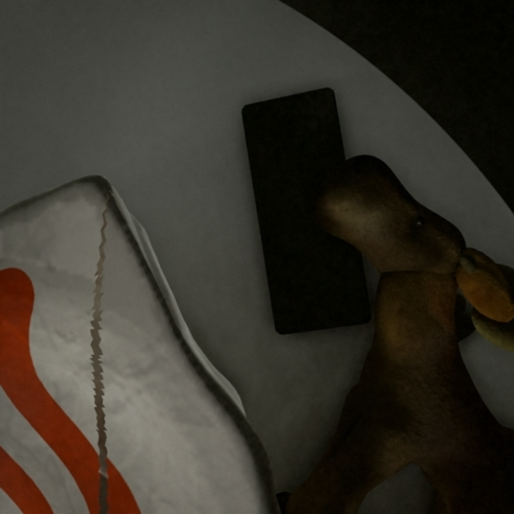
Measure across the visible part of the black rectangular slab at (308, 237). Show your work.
Actual span ≈ 12.3 cm
Opposite edges: (285, 96), (324, 329)
Apparent span = √((324 − 285)² + (329 − 96)²) = 236 px
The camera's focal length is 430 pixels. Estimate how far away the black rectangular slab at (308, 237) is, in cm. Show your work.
Distance = focal length × actual span ÷ apparent span = 430 × 12.3 ÷ 236 = 22.4 cm
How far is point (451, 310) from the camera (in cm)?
18.6
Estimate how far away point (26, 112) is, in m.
0.284
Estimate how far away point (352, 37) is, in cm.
131.6
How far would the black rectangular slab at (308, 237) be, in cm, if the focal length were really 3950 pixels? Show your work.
Distance = focal length × actual span ÷ apparent span = 3950 × 12.3 ÷ 236 = 205.9 cm
